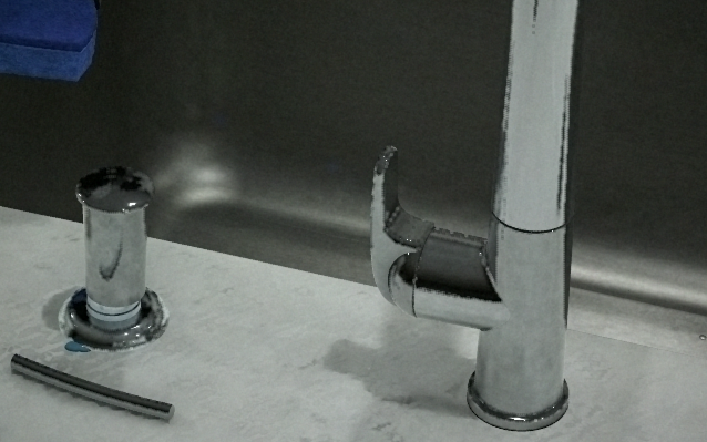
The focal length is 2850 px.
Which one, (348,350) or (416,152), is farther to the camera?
(416,152)

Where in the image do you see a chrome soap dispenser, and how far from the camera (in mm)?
[124, 205], 1348 mm

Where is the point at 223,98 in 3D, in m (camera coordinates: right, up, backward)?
(-0.087, 0.082, -1.894)

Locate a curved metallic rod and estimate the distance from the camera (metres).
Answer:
(99,389), 1.351 metres

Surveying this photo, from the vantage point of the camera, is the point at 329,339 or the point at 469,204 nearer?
the point at 329,339

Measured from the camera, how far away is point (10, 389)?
1.36 m

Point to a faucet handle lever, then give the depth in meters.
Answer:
(395, 280), 1.326 meters

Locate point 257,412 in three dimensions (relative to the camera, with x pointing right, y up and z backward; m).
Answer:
(-0.046, -0.091, -1.352)

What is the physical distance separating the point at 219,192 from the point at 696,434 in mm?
619

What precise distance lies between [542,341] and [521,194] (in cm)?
8.4

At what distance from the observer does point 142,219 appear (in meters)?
1.36

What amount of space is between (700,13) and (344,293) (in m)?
0.43

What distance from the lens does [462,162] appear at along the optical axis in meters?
1.87

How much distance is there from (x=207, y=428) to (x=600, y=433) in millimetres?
185

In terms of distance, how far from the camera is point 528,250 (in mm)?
1289

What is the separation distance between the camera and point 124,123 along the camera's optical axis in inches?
73.37

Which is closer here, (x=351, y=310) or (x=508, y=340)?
(x=508, y=340)

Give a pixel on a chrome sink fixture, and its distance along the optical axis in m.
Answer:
(104,322), 1.390 m

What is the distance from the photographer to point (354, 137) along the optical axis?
1.88m

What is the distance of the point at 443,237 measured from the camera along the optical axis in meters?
1.33

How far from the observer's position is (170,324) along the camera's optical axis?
140.5 centimetres
